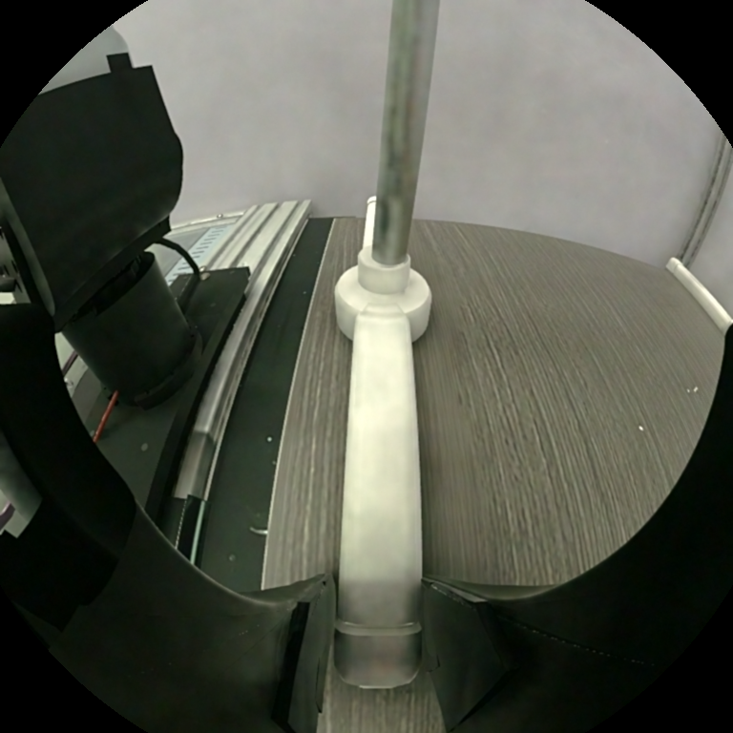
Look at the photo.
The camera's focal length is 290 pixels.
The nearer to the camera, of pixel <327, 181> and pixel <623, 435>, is pixel <623, 435>.
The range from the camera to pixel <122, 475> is 9.7 centimeters.
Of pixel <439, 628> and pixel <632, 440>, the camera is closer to pixel <439, 628>.
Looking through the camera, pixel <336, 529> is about 10.7 centimeters away.
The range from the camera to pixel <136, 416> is 11.8 centimeters.
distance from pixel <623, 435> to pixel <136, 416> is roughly 27.4 centimeters
